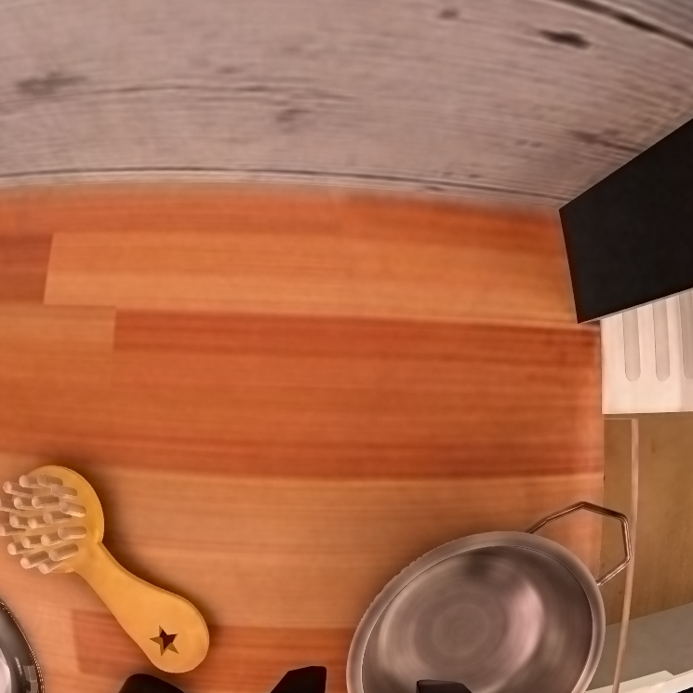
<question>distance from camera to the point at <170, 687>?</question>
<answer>around 0.162 m</answer>
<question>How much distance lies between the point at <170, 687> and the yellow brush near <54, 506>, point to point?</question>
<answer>around 0.082 m</answer>
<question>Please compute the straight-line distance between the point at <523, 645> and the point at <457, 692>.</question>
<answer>around 0.087 m</answer>
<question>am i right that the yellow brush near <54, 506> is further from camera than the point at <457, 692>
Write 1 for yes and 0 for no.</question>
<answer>1</answer>
